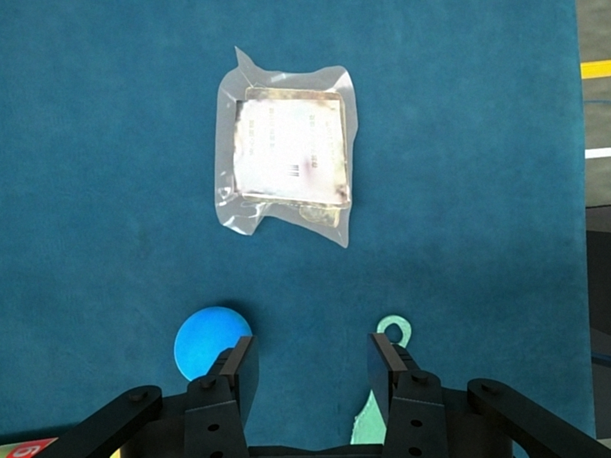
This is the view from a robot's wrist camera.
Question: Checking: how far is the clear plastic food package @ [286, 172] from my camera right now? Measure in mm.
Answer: 266 millimetres.

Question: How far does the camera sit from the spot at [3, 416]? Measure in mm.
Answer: 323 millimetres.

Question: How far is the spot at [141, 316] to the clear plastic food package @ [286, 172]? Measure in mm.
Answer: 195 millimetres.

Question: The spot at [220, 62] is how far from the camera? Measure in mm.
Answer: 299 millimetres.

